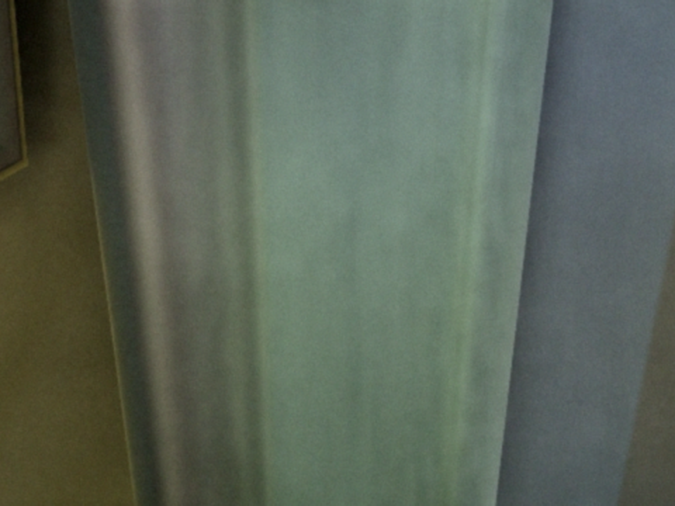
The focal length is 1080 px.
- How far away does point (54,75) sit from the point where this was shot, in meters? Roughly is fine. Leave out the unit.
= 0.11
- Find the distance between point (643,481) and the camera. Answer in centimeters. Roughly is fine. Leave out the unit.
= 9
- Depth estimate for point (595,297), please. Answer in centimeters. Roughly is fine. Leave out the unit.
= 8
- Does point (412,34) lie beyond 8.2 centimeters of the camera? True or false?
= false
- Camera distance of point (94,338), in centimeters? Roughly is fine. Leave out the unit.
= 13
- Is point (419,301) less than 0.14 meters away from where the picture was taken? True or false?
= true
